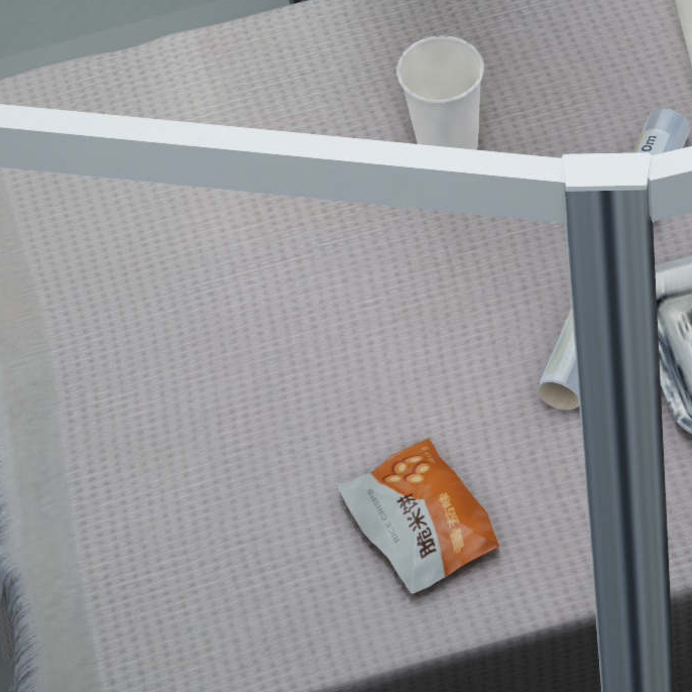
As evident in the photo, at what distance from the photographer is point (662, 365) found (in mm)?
3338

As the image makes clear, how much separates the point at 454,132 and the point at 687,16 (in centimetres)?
26.0

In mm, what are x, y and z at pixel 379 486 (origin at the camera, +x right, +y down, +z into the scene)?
(27, 114, 3285)

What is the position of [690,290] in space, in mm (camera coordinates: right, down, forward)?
(289, -47, 3403)

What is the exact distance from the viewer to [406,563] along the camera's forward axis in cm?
324.6

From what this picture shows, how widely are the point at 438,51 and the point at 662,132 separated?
204 millimetres

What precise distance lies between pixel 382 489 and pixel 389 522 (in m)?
0.03

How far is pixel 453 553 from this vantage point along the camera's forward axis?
324.8 centimetres

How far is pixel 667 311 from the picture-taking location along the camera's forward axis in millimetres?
3392

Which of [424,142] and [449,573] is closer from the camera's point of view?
[449,573]

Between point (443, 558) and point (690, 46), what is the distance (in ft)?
1.89

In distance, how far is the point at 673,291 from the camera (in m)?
3.40

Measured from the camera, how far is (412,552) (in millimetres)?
3245

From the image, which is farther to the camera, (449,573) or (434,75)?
(434,75)

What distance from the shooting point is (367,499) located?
3.28 meters

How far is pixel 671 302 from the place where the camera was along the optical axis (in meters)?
3.40
